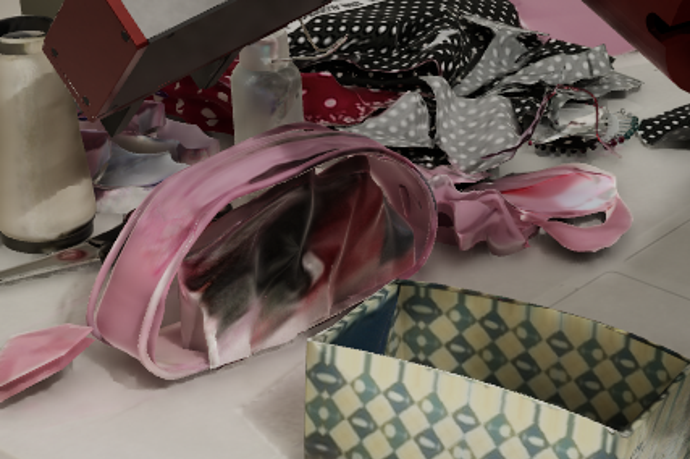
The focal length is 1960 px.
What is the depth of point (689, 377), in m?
0.80
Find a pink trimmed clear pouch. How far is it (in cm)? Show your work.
Pixel: (239, 244)
Edge pixels: (162, 181), (245, 358)
Size in the image = sqrt((245 - 162)**2 + (358 - 181)**2) = 195 px
True size ~ 9.1 cm
Depth = focal length * true size / size in the image = 1960 * 9.1 / 195 = 91.5 cm
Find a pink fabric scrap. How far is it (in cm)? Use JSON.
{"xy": [475, 217], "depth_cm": 100.8}
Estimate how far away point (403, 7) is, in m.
1.18
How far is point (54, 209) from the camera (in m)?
1.01
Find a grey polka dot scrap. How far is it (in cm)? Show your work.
Pixel: (495, 115)
Edge pixels: (436, 128), (515, 108)
Size in the image = sqrt((515 - 436)**2 + (128 - 108)**2) = 81 px
True size ~ 4.7 cm
Depth = focal length * true size / size in the image = 1960 * 4.7 / 81 = 113.7 cm
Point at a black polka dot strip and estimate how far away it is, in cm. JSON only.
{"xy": [655, 131], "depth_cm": 113.6}
